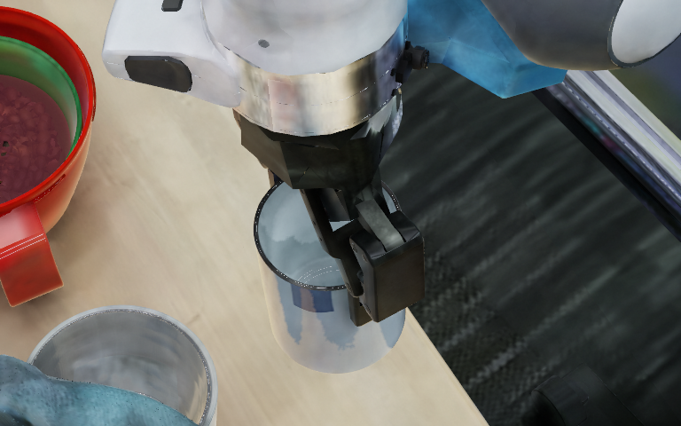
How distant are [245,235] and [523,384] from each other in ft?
3.57

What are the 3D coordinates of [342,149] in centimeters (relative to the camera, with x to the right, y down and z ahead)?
(0.1, -2.8, 107.0)

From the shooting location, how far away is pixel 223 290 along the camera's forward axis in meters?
1.37

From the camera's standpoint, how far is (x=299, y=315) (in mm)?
1194

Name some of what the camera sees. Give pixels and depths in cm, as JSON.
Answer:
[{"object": "white cup", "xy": [214, 385], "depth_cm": 120.2}, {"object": "green bowl", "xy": [42, 70], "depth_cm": 137.7}]

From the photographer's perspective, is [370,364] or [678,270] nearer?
[370,364]

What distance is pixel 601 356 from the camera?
8.041 ft

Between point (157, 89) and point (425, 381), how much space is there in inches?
9.77

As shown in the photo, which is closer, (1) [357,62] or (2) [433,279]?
(1) [357,62]

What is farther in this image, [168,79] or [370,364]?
[370,364]

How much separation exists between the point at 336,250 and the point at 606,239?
4.651 ft

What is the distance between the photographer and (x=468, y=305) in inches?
97.86

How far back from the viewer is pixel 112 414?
3.831ft

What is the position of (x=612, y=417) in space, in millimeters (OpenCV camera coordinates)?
(266, 200, 2385)

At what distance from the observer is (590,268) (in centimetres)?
250.5

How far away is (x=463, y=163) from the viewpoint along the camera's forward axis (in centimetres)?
257.7

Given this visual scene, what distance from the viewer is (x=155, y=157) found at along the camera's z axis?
1413mm

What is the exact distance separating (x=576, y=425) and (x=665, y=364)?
0.423 feet
